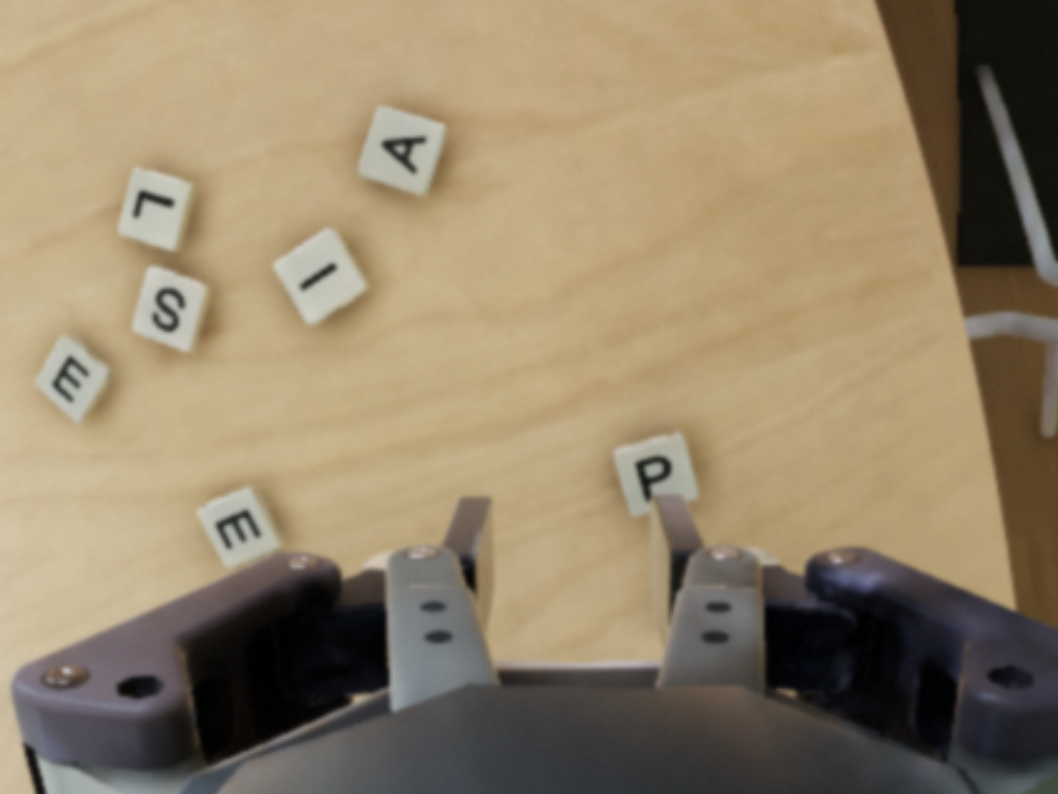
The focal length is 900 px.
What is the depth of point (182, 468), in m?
0.229
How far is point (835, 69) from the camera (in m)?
0.226
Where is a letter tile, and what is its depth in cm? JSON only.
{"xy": [395, 154], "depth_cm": 22.1}
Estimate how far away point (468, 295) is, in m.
0.227
